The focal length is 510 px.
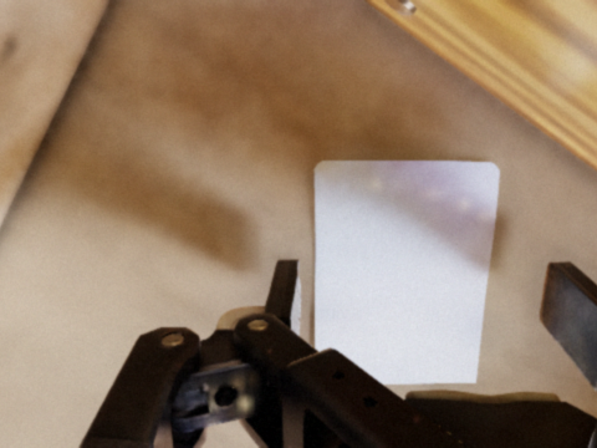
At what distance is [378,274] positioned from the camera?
175 millimetres

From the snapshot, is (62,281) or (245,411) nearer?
(245,411)

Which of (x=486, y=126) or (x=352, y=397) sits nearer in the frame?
(x=352, y=397)

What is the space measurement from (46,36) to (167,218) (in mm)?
66

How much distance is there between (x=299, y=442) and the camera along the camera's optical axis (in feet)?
0.32

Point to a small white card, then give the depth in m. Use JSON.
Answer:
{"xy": [416, 293], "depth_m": 0.177}

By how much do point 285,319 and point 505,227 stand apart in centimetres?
8.8

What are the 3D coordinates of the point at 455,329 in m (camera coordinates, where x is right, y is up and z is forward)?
(0.057, -0.038, 0.181)

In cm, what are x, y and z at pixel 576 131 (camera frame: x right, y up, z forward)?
(6.4, 2.1, 11.4)

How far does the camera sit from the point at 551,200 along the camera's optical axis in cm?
16.5

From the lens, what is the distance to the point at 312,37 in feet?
0.49

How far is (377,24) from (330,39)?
0.048 ft

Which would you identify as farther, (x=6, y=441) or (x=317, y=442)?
(x=6, y=441)

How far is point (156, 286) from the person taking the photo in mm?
181

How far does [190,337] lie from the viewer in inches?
4.47

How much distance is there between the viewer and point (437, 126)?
158mm

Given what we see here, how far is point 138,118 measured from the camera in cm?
16.1

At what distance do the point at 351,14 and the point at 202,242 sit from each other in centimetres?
8.7
